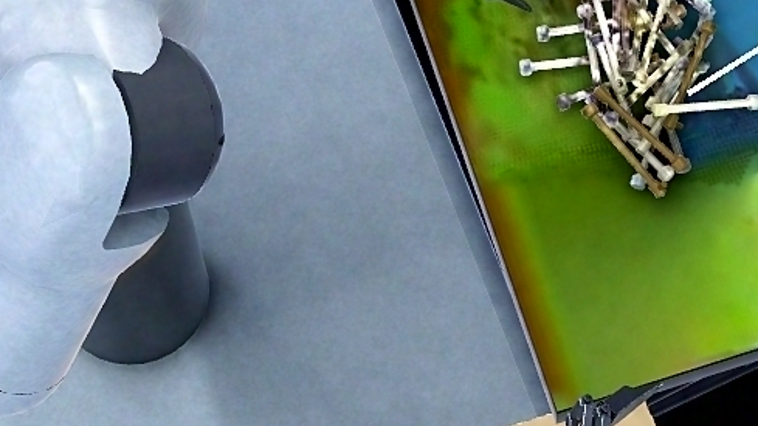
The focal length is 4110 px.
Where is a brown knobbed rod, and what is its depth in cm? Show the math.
Pixel: (659, 188)
Opposite edges: (586, 106), (664, 194)
Span in pixels = √((664 − 586)² + (194 − 106)²) = 118 px
Real span ≈ 8.3 cm
Distance from the camera = focal length × real span ÷ span in pixels = 4110 × 8.3 ÷ 118 = 289.1 cm
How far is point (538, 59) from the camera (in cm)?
293.3
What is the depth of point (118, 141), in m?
2.350
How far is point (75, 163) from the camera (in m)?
2.344
